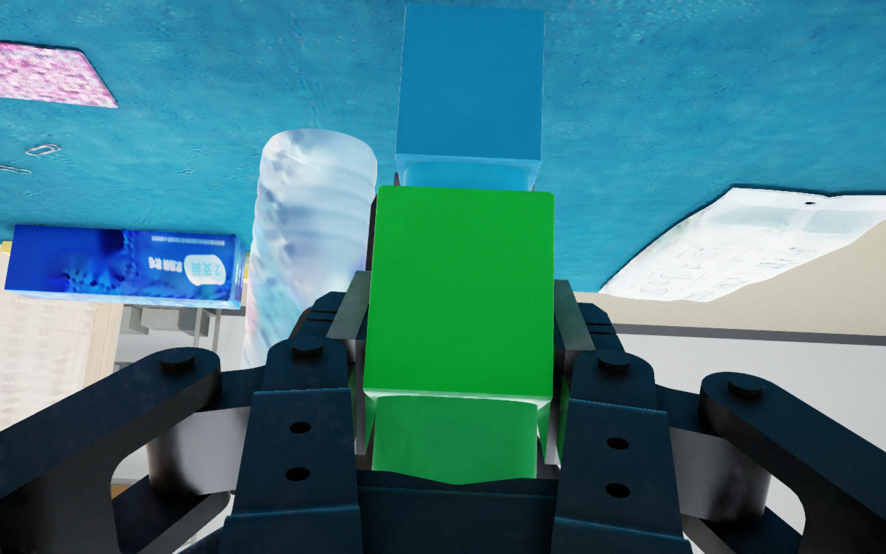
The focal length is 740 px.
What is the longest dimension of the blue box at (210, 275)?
It's about 19.0 cm long.

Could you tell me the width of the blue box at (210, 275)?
roughly 6.4 cm

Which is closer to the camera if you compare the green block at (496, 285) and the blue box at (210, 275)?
the green block

